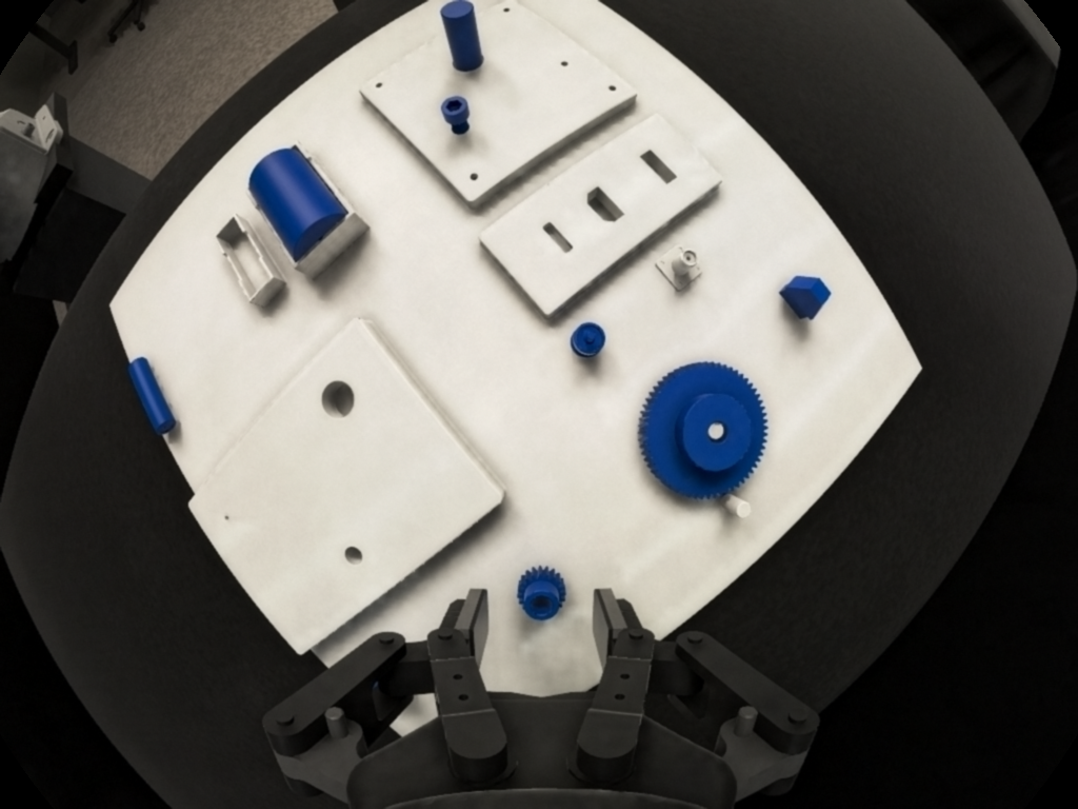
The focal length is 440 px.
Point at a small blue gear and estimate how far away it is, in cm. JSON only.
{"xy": [542, 586], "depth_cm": 17.9}
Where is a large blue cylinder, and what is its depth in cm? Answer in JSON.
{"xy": [306, 206], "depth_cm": 16.2}
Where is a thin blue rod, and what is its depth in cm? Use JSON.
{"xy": [165, 425], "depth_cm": 18.8}
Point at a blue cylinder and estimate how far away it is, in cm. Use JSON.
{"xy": [463, 11], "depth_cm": 14.4}
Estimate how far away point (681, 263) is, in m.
0.180
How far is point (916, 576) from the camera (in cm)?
20.1
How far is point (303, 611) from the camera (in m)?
0.183
